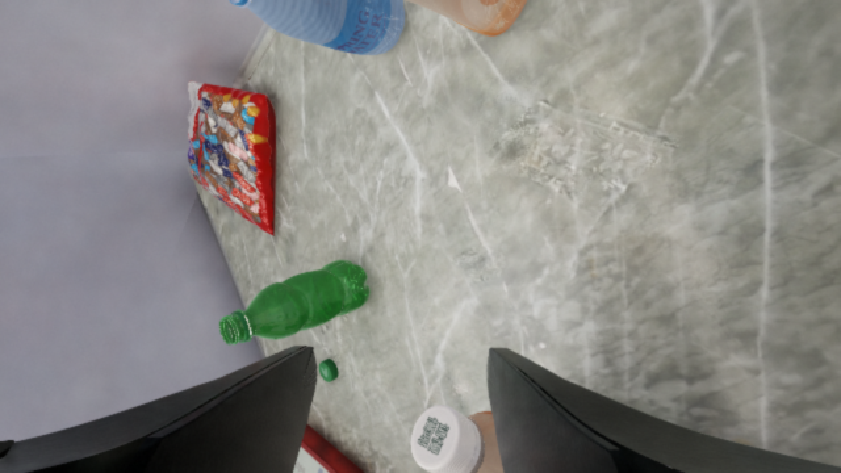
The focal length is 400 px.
Query: What is the separation between the fingertips and the surface at <655, 375>?
Result: 25.2 cm.
Query: Is the green bottle @ <297, 312> rightward of where the gripper currently is? (yes/no)
Result: No.
Query: Would you say the surface at <716, 90> is left or right of the gripper?
Result: Right.
